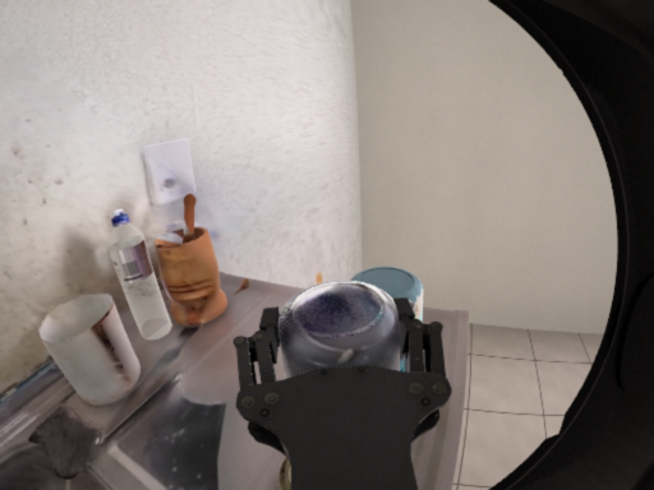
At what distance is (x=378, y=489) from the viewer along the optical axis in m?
0.07

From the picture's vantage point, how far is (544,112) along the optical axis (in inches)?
44.23

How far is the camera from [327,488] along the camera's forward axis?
0.07 metres

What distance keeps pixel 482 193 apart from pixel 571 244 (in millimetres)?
636

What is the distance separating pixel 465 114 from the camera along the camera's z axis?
1311mm

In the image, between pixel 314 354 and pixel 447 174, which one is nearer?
pixel 314 354

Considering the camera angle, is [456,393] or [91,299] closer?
[456,393]

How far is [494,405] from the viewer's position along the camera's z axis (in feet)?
3.66

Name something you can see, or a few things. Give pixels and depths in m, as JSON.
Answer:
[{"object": "clear plastic bottle", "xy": [136, 289], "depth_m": 0.401}, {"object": "orange-brown container", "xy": [187, 290], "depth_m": 0.458}, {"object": "reddish-brown utensil", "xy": [189, 216], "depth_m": 0.501}]

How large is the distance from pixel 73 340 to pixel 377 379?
355mm

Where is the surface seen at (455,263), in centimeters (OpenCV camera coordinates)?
(75.4, 10.9, 163.4)

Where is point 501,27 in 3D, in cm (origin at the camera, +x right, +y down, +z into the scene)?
(88.6, -110.7, 103.8)

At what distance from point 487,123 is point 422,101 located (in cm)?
36.0

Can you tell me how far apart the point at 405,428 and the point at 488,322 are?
6.299 ft

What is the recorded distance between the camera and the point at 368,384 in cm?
11.4

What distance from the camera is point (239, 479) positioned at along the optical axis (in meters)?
0.23

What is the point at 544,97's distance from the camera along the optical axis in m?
1.09

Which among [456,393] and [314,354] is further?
[456,393]
